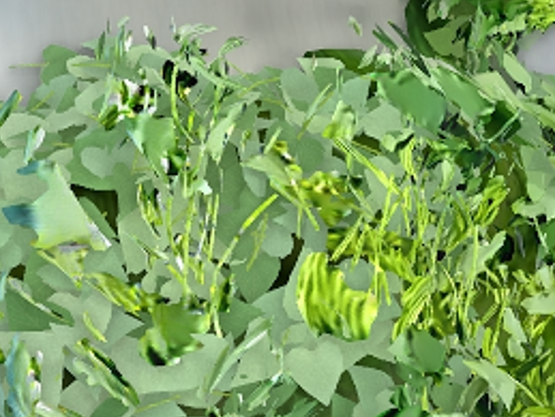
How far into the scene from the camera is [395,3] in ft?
3.920

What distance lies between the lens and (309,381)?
2.806 feet

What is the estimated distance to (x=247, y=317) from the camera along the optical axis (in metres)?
0.858

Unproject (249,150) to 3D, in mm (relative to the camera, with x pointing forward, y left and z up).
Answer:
(889, 34, 69)

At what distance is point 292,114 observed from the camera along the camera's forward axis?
96.4 cm

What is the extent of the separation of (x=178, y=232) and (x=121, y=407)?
201 mm

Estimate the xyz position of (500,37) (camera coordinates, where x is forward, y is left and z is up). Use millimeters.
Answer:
(1216, -352, 273)

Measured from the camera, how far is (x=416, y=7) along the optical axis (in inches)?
46.66

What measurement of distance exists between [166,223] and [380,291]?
250 millimetres

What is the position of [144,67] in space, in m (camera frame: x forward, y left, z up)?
(0.949, 0.171, 0.182)

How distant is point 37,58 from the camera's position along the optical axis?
1015 millimetres

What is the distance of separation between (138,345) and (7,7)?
1.781 feet

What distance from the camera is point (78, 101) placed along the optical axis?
912mm

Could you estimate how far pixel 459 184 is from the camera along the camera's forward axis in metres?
0.930

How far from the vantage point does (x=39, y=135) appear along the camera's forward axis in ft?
2.509
